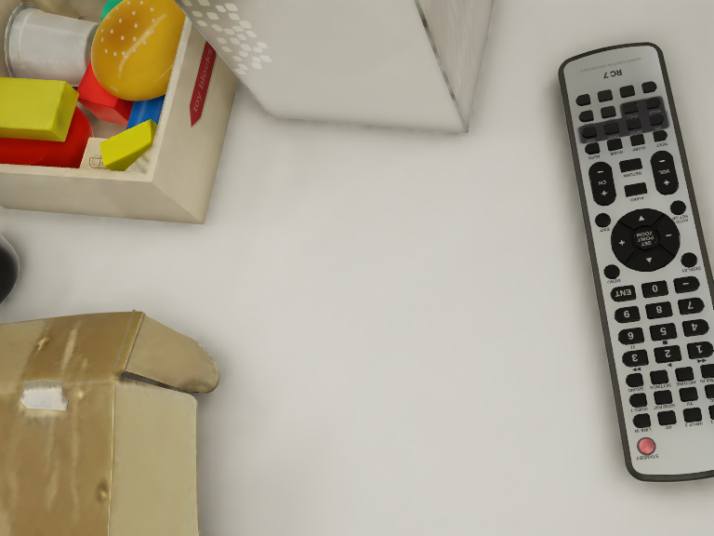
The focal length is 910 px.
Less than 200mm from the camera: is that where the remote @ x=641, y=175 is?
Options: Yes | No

No

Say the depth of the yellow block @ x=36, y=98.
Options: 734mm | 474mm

474mm

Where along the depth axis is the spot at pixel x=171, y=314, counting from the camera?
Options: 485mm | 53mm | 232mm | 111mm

485mm

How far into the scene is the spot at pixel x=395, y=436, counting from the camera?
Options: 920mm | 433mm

433mm

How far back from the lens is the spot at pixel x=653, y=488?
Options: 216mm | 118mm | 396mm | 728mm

396mm

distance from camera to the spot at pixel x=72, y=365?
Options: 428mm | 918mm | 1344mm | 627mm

428mm

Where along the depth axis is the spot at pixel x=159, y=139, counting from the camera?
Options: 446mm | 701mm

446mm

